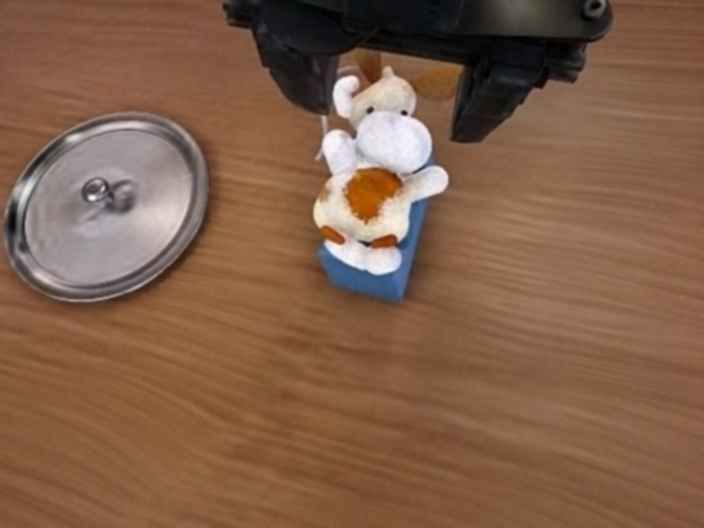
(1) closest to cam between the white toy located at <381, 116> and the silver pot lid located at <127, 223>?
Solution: white toy
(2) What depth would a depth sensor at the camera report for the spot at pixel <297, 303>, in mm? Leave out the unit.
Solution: 311
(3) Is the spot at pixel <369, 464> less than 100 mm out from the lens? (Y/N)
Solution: N
